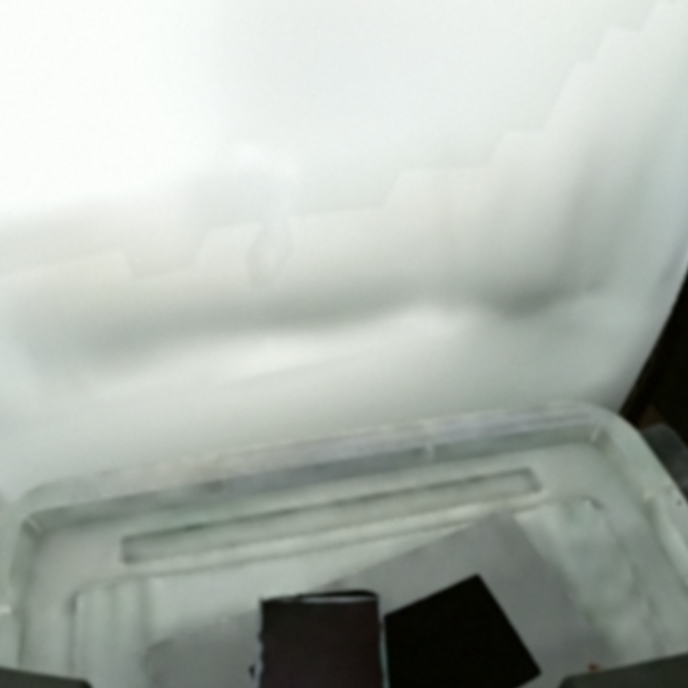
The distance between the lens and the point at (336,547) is 0.274m.
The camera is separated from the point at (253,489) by 0.295m.
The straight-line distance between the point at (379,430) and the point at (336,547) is 0.072m.
